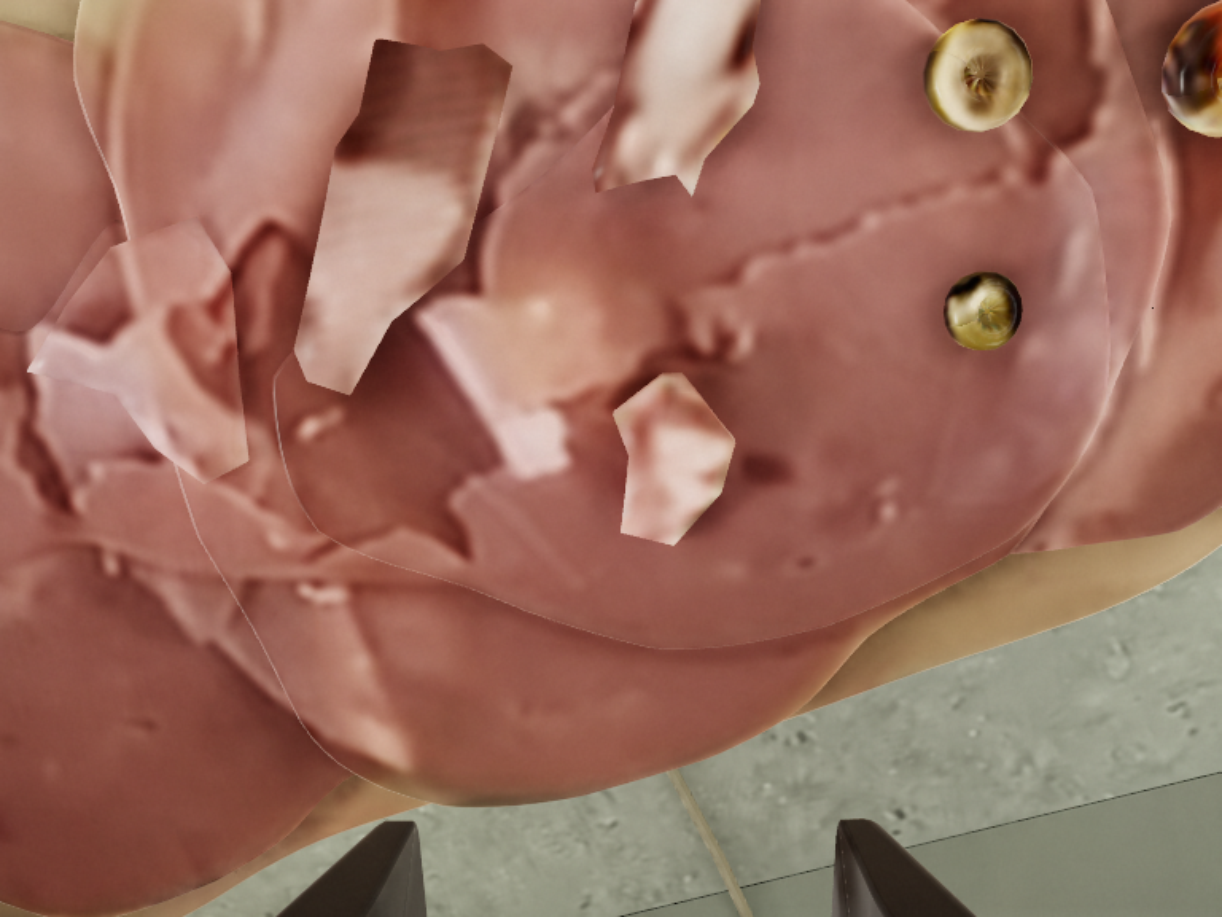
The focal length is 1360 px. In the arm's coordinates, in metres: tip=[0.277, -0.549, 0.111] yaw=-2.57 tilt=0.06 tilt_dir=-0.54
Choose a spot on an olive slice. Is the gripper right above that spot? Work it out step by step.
Olive slice: pixel (984, 62)
Spot straight below the gripper: (649, 450)
Offset right in the picture ≈ 0.047 m
Offset up in the picture ≈ 0.056 m
Picture right, in the arm's axes = (cos(yaw), sin(yaw)) = (cos(-2.57), sin(-2.57)) = (-0.841, -0.541)
Picture up, in the arm's axes = (-sin(yaw), cos(yaw)) = (0.541, -0.841)
Move = offset right × picture right + offset up × picture up = 0.047 × (-0.841, -0.541) + 0.056 × (0.541, -0.841) = (-0.009, -0.073) m
Goal = tip + move = (0.277, -0.549) + (-0.009, -0.073) = (0.268, -0.622) m
Distance to move = √((-0.009)² + (-0.073)²) = 0.074 m
Lined up (within 0.02 m)? 0.074 ≥ 0.02, so no
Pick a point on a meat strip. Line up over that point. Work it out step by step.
Meat strip: pixel (678, 112)
Spot straight below the gripper: (649, 450)
Offset right in the picture ≈ 0.004 m
Offset up in the picture ≈ 0.049 m
Picture right, in the arm's axes = (cos(yaw), sin(yaw)) = (cos(-2.57), sin(-2.57)) = (-0.841, -0.541)
Picture up, in the arm's axes = (-sin(yaw), cos(yaw)) = (0.541, -0.841)
Move = offset right × picture right + offset up × picture up = 0.004 × (-0.841, -0.541) + 0.049 × (0.541, -0.841) = (0.023, -0.043) m
Goal = tip + move = (0.277, -0.549) + (0.023, -0.043) = (0.300, -0.592) m
Distance to move = √(0.023² + (-0.043)²) = 0.049 m
Already lined up (within 0.02 m)? 0.049 ≥ 0.02, so no
